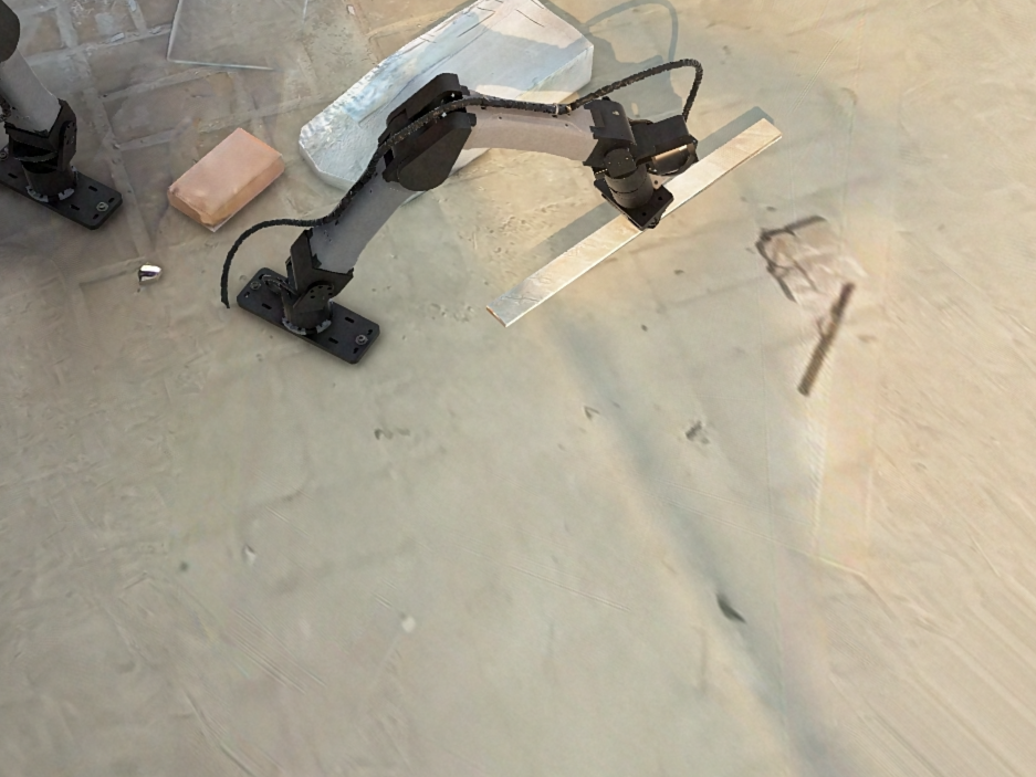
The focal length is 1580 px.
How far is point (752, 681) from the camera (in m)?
1.989
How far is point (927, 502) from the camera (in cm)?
215.5
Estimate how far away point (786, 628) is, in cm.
203.3
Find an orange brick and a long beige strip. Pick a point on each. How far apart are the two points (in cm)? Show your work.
Orange brick: pixel (231, 161), depth ≈ 229.6 cm
Long beige strip: pixel (590, 250), depth ≈ 222.5 cm
Offset across the image ≈ 54.2 cm
Depth offset = 229.6 - 222.5 = 7.1 cm
Total distance = √(offset across the image² + depth offset²) = √(54.2² + 7.1²) = 54.7 cm
